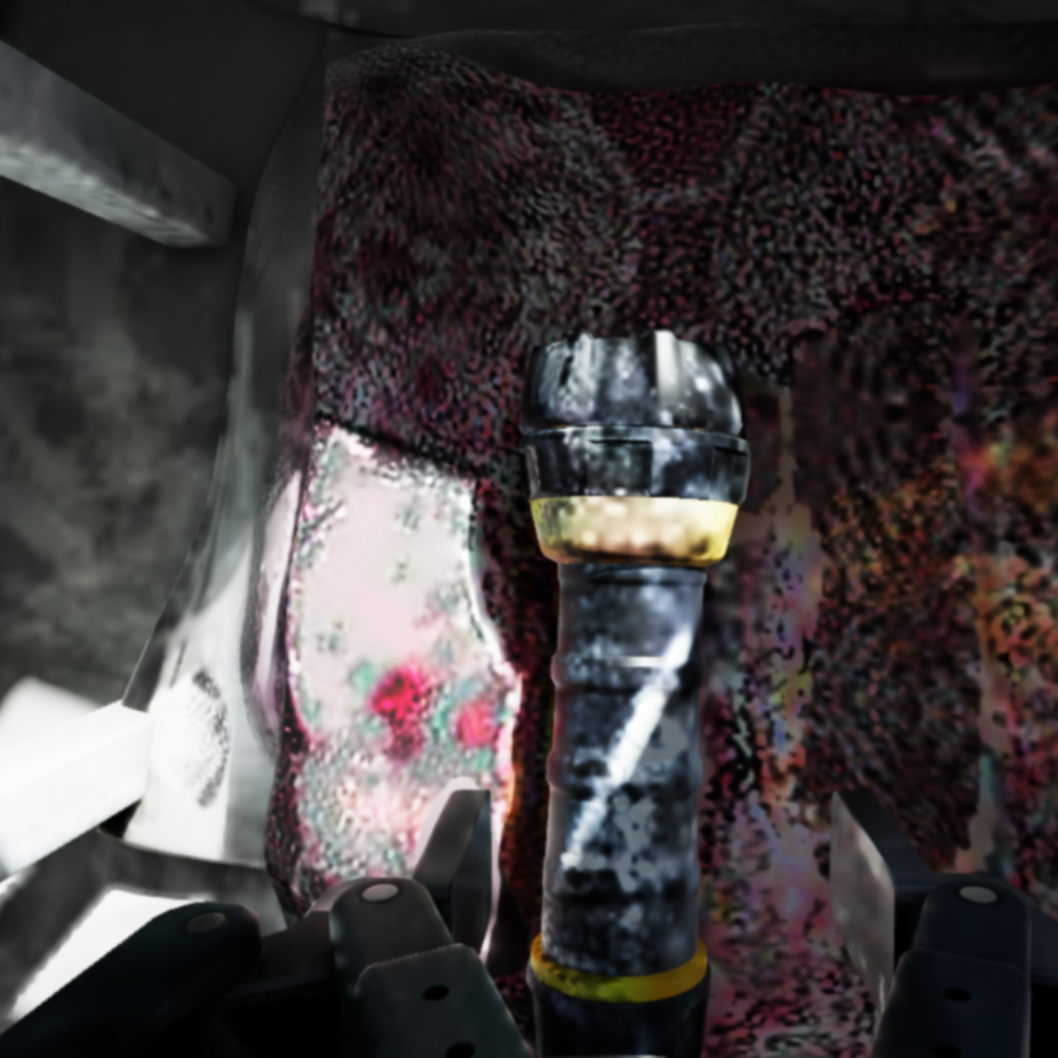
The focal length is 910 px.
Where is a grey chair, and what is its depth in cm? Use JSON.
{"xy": [88, 163], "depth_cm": 31.3}
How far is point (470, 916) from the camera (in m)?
0.133
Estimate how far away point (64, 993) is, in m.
0.090
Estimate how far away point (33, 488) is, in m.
0.419
